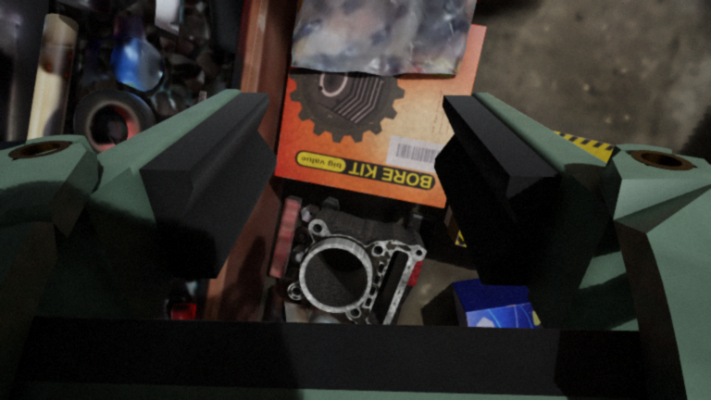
Between the grey engine cylinder block at [347, 292] and the red strip at [285, 247], the distance is 9.5 cm.
As far as I can tell, the small blue-grey cylinder at [138, 68] is 28.2 cm from the camera.
Along the camera's viewing axis, the spot at pixel [452, 233] is 35.1 cm out.
Of the red strip at [285, 247] and the spot at pixel [31, 308], the one sitting further away is the red strip at [285, 247].
In camera coordinates, the spot at pixel [559, 309] has a depth of 5.0 cm.
